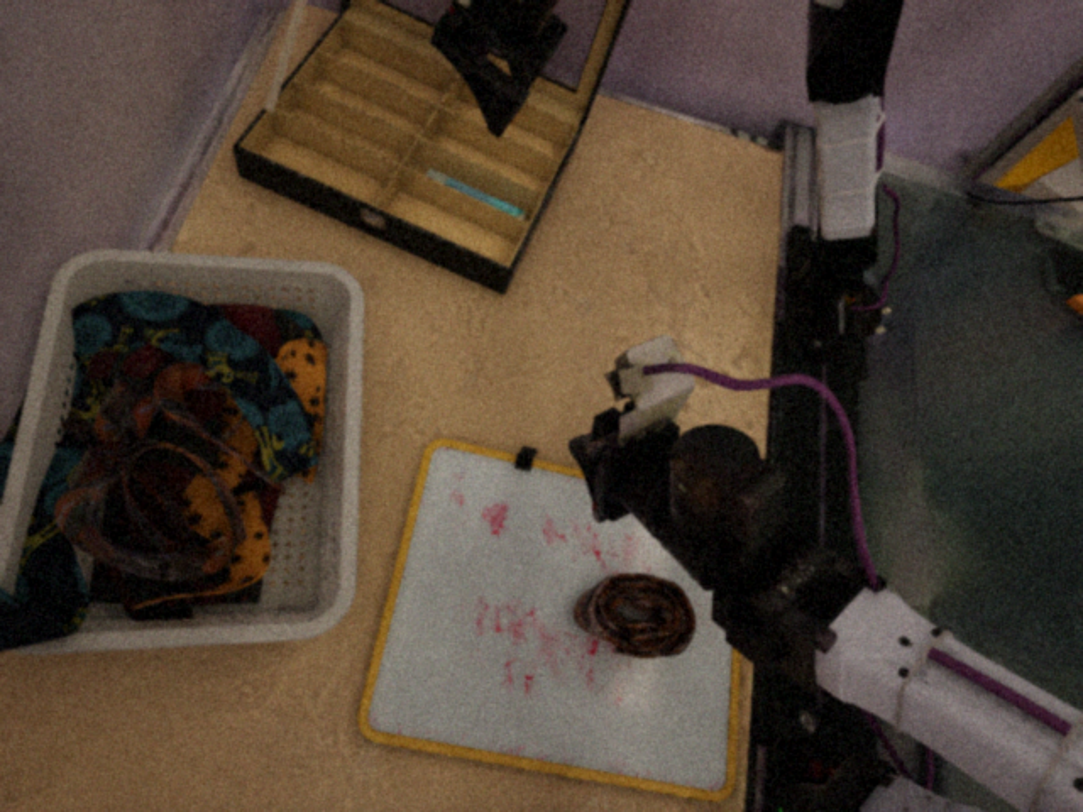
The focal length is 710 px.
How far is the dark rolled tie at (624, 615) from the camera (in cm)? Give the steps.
Physical size ≈ 11.5 cm
Opposite edges: (571, 615), (695, 615)
Apparent size = 695 - 571 = 124 px
Depth = focal length · physical size / apparent size = 710 · 11.5 / 124 = 65.8 cm
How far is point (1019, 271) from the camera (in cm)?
103.1
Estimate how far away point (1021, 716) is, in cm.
36.1
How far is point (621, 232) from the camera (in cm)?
91.5
